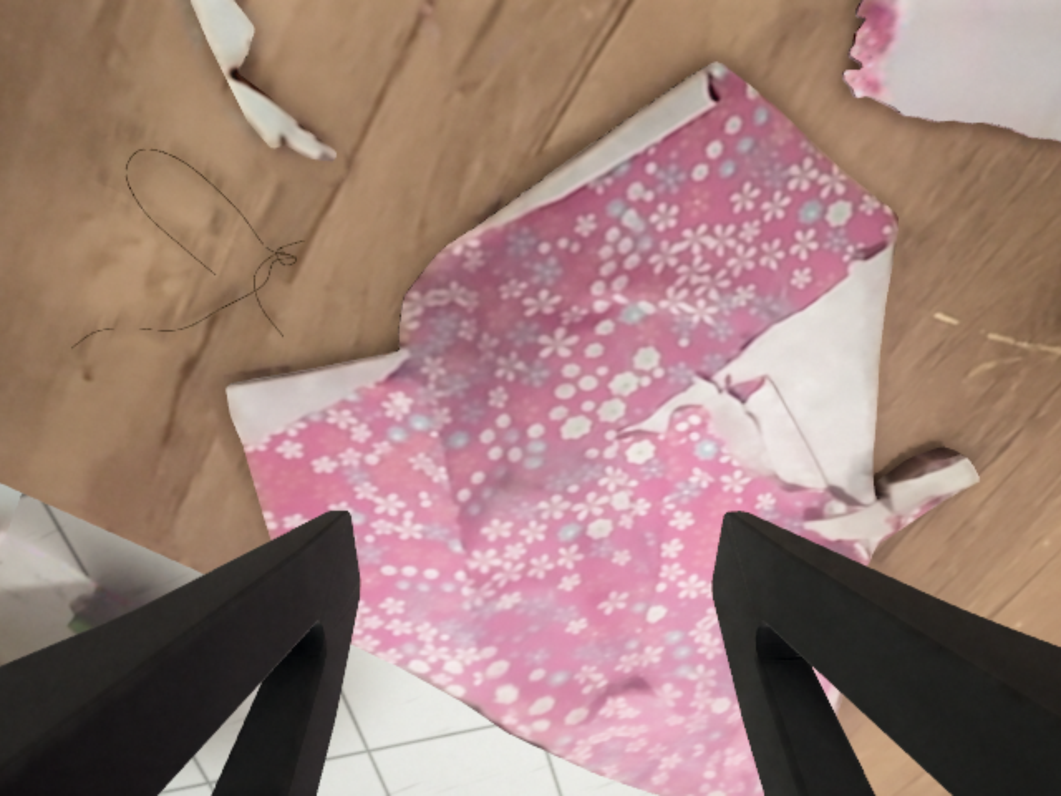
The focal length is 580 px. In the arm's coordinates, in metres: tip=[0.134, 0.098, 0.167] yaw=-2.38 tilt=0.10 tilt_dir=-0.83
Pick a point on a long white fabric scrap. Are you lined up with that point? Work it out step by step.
Long white fabric scrap: pixel (237, 29)
Going straight down, the gripper lands at: (525, 337)
Offset right in the picture ≈ -0.089 m
Offset up in the picture ≈ 0.096 m
Picture right, in the arm's axes = (cos(yaw), sin(yaw)) = (cos(-2.38), sin(-2.38)) = (-0.724, -0.690)
Picture up, in the arm's axes = (-sin(yaw), cos(yaw)) = (0.690, -0.724)
Move = offset right × picture right + offset up × picture up = -0.089 × (-0.724, -0.690) + 0.096 × (0.690, -0.724) = (0.131, -0.008) m
Goal = tip + move = (0.134, 0.098) + (0.131, -0.008) = (0.265, 0.090) m
Length of the move = √(0.131² + (-0.008)²) = 0.131 m
Lined up (within 0.02 m)? 0.131 ≥ 0.02, so no
